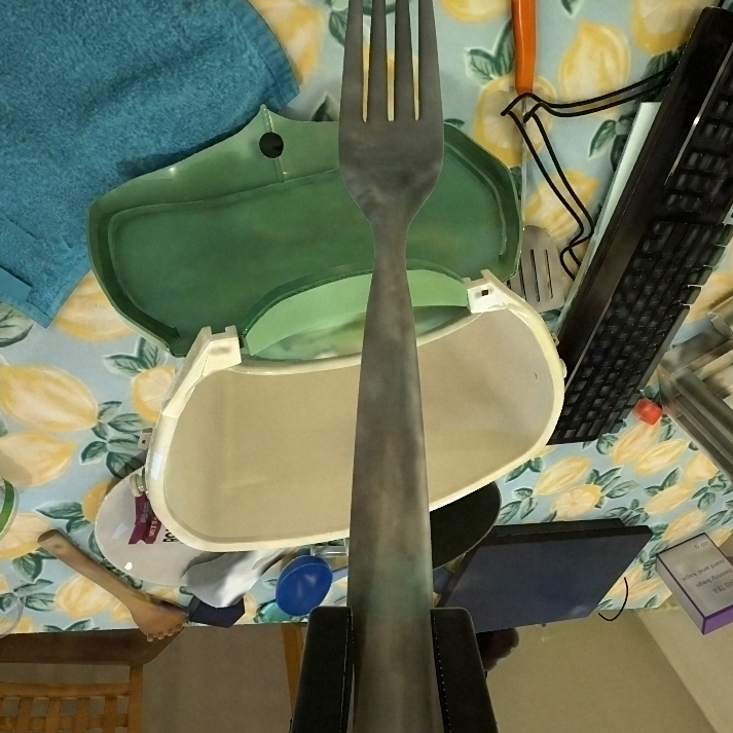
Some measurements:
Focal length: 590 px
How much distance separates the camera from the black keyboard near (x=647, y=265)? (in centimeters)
Approx. 58.3cm.
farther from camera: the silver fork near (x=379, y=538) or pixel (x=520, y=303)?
Pixel (x=520, y=303).
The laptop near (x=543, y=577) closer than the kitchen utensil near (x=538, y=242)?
No.
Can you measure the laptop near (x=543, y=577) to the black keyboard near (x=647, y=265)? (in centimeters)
Approx. 53.4cm.
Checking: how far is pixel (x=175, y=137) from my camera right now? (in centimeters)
Approx. 43.0cm.
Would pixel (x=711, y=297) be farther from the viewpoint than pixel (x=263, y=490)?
Yes.
